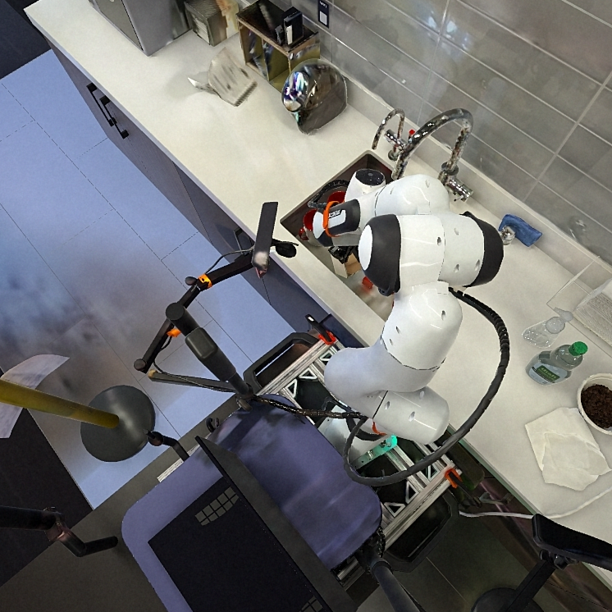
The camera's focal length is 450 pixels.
How far does the laptop computer at [223, 528] lie from the point of view of this shot? Answer in a sentence.
Along the camera's viewing axis, the laptop computer at [223, 528] is 0.934 m out.
How far does the white napkins at [572, 455] lie from the point of view of this shot? Answer in a sentence.
Along the camera's viewing axis, the white napkins at [572, 455] is 1.134 m out.
How far does pixel [473, 395] lie from the point of view of this shot? Answer in a sentence.
Along the camera's viewing axis, pixel [473, 395] is 1.204 m out.
